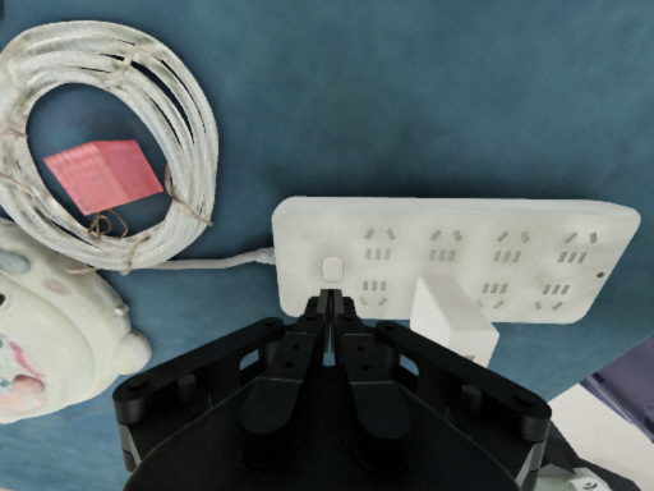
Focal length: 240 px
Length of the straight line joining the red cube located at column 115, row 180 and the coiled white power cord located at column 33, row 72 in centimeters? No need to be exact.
7 cm
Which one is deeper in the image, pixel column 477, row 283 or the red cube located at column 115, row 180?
Pixel column 477, row 283
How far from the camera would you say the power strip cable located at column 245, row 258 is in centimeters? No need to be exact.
18 cm
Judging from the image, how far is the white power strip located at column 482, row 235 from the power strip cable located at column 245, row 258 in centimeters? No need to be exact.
17 cm
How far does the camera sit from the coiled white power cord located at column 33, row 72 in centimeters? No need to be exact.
13 cm
